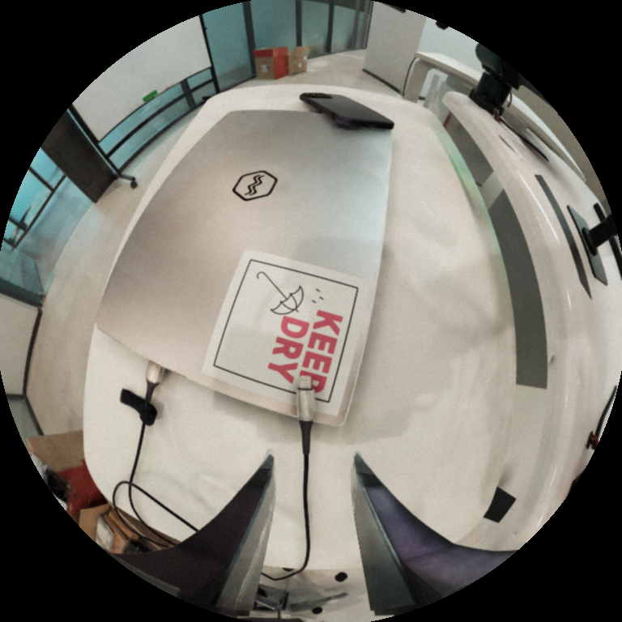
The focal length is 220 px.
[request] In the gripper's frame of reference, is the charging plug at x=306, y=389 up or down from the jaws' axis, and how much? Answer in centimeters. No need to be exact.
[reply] Up 2 cm
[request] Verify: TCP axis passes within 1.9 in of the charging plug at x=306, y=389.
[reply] Yes
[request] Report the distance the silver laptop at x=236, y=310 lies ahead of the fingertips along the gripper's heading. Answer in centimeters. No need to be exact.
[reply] Approx. 6 cm
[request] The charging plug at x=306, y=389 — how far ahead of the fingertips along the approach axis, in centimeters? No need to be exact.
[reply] Approx. 4 cm
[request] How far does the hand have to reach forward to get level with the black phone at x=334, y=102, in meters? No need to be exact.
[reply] Approx. 0.20 m
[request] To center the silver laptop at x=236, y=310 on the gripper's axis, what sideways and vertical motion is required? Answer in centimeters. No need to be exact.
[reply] Left 5 cm; up 6 cm
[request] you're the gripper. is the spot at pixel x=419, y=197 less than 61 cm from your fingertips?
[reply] Yes
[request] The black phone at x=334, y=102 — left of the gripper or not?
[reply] No
